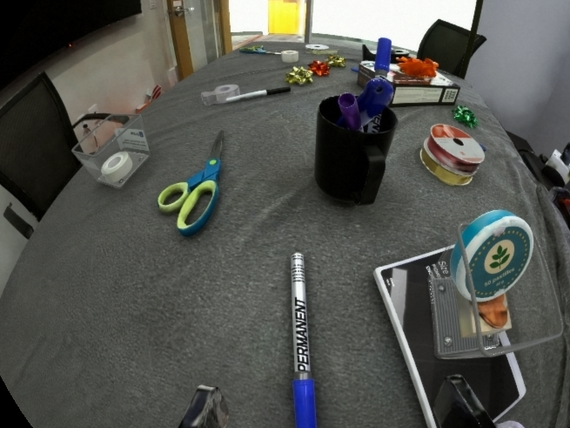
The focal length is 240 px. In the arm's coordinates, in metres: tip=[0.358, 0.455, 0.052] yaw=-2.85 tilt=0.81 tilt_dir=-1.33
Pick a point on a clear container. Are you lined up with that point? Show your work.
Clear container: at (534, 313)
Going straight down, the gripper lands at: (316, 381)
Error right in the image ≈ 0.185 m
Error up in the image ≈ 0.022 m
Image right, in the arm's axes = (cos(yaw), sin(yaw)) = (cos(-2.85), sin(-2.85)) = (-0.958, -0.287)
Image up, in the arm's axes = (-sin(yaw), cos(yaw)) = (0.287, -0.958)
Move = error right × image right + error up × image up = 0.185 × (-0.958, -0.287) + 0.022 × (0.287, -0.958) = (-0.171, -0.074) m
New position = tip + move = (0.358, 0.455) + (-0.171, -0.074) = (0.187, 0.381) m
Length of the move = √((-0.171)² + (-0.074)²) = 0.186 m
Lined up (within 0.02 m)? 0.186 ≥ 0.02, so no
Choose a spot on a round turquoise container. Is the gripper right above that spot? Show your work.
Round turquoise container: at (499, 245)
Going straight down, the gripper lands at: (316, 381)
Error right in the image ≈ 0.127 m
Error up in the image ≈ 0.073 m
Image right, in the arm's axes = (cos(yaw), sin(yaw)) = (cos(-2.85), sin(-2.85)) = (-0.958, -0.287)
Image up, in the arm's axes = (-sin(yaw), cos(yaw)) = (0.287, -0.958)
Move = error right × image right + error up × image up = 0.127 × (-0.958, -0.287) + 0.073 × (0.287, -0.958) = (-0.101, -0.106) m
New position = tip + move = (0.358, 0.455) + (-0.101, -0.106) = (0.257, 0.349) m
Length of the move = √((-0.101)² + (-0.106)²) = 0.146 m
Lined up (within 0.02 m)? 0.146 ≥ 0.02, so no
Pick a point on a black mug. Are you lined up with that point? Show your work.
Black mug: at (345, 178)
Going straight down, the gripper lands at: (316, 381)
Error right in the image ≈ 0.027 m
Error up in the image ≈ 0.186 m
Image right, in the arm's axes = (cos(yaw), sin(yaw)) = (cos(-2.85), sin(-2.85)) = (-0.958, -0.287)
Image up, in the arm's axes = (-sin(yaw), cos(yaw)) = (0.287, -0.958)
Move = error right × image right + error up × image up = 0.027 × (-0.958, -0.287) + 0.186 × (0.287, -0.958) = (0.028, -0.186) m
New position = tip + move = (0.358, 0.455) + (0.028, -0.186) = (0.386, 0.269) m
Length of the move = √(0.028² + (-0.186)²) = 0.188 m
Lined up (within 0.02 m)? 0.188 ≥ 0.02, so no
